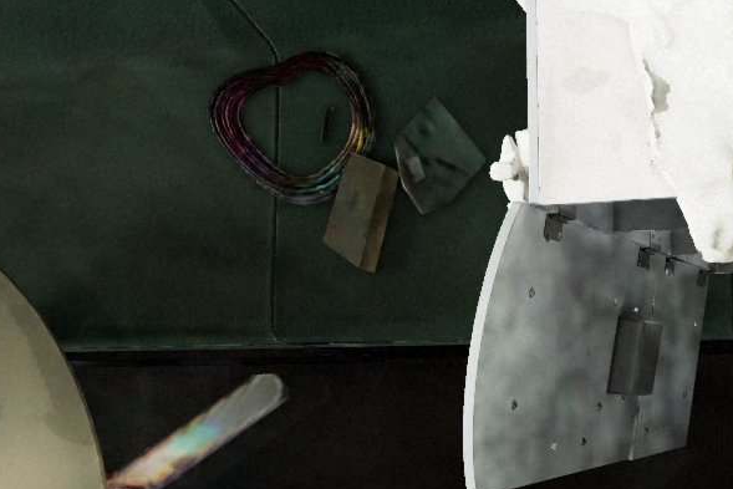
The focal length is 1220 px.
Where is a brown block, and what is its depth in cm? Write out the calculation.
Location: (361, 238)
Edge pixels: (347, 259), (375, 161)
Span in pixels = √((375 - 347)² + (259 - 161)²) = 102 px
True span ≈ 15.8 cm
Depth = focal length × true span / span in pixels = 1220 × 15.8 / 102 = 189.0 cm
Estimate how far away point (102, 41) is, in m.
2.048
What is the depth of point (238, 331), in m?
2.028
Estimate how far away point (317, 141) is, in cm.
199.4
